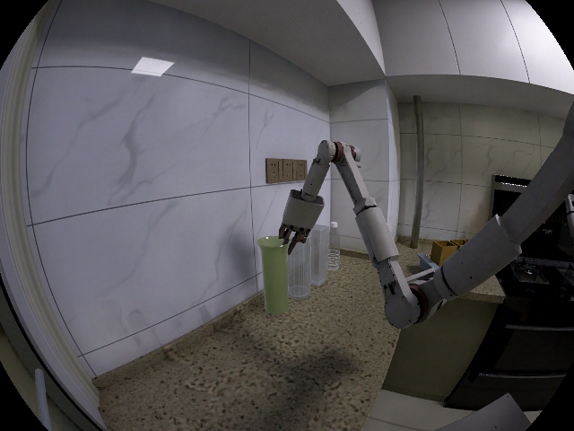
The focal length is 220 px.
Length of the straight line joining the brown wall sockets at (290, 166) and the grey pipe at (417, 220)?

33.8 in

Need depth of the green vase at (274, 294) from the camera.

24.8 in

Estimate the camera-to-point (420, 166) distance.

43.0 in

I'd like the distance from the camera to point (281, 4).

15.8 in

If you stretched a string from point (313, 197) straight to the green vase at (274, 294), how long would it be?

12.4 in

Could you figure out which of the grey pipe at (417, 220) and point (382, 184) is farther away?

the grey pipe at (417, 220)

